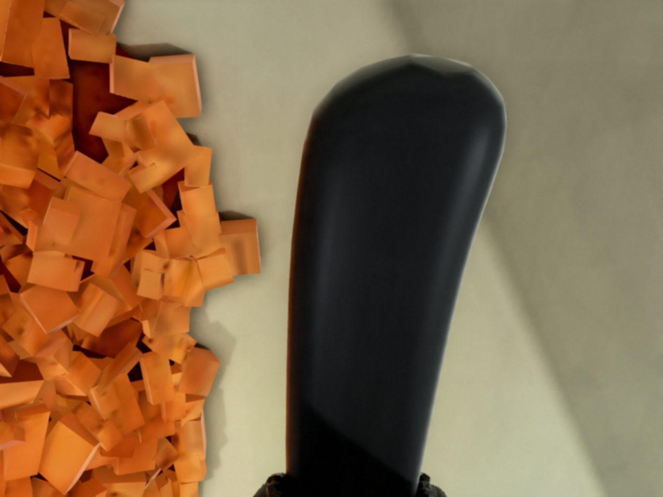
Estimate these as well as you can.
Operator: Compute the norm of the vector from the carrot cube near column 178, row 94 to the black handled kitchen knife near column 397, row 183. Round it. Spell it out.
Robot: seven centimetres
Operator: What depth would a depth sensor at the camera report for the black handled kitchen knife near column 397, row 183? Round it. Spell it out.
Robot: six centimetres
Operator: Which has the larger distance to the camera, the carrot cube near column 178, row 94 or pixel column 533, row 417?
Robot: pixel column 533, row 417
Operator: What's the range from the camera to pixel column 340, row 436? Round it. Spell it out.
Robot: eight centimetres
Operator: Find the distance between pixel column 533, row 417 and pixel column 502, row 34. Round it. Spell it out.
Robot: nine centimetres
Operator: If you measured from the camera, how much farther would pixel column 611, row 222 be than pixel column 392, row 252? Round it. Spell it out.
Robot: eight centimetres
